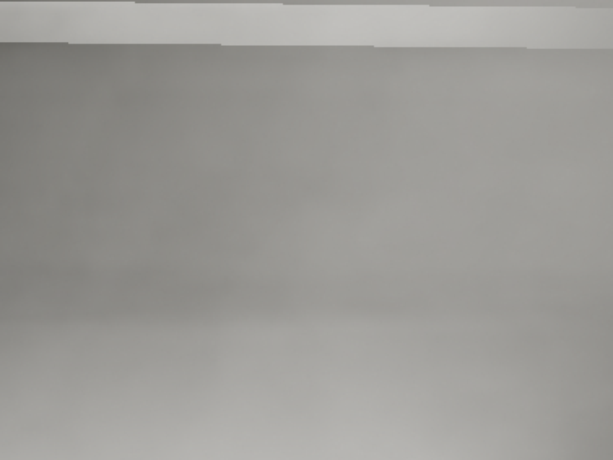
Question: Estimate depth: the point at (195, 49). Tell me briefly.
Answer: The camera is 78 millimeters from the point at (195, 49).

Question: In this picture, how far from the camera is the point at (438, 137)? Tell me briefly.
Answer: The point at (438, 137) sits about 79 millimeters away.

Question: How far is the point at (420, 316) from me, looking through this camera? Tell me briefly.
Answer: 83 millimeters from the camera.

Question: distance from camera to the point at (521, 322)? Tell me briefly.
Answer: 82 millimeters, roughly.

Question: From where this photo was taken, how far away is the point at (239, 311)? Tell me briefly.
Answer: Maybe 83 millimeters.

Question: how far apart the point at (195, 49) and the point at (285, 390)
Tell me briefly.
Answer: The distance is about 27 millimeters.

